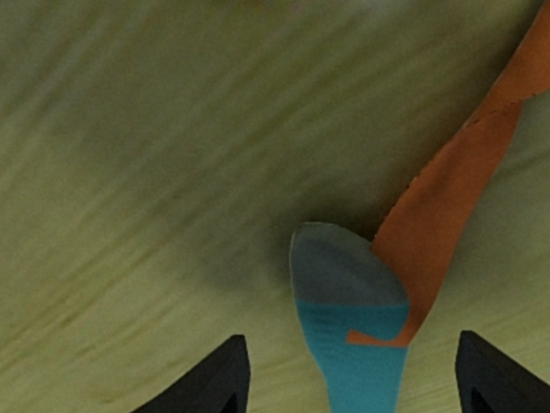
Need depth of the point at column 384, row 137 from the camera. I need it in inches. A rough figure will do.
Looks like 4 in.
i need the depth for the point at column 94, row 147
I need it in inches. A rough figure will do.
Close to 4 in.
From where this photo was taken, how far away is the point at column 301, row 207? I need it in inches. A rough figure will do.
About 4 in.
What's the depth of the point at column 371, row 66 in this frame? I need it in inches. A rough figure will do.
3 in from the camera.
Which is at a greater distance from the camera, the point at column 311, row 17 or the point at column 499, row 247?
The point at column 499, row 247 sits farther back.
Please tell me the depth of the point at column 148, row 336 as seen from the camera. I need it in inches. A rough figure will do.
Around 6 in.
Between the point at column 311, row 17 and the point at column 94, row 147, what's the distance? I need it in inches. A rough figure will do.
I get 2 in.
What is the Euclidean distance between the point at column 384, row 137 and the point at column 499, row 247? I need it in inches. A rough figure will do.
approx 2 in
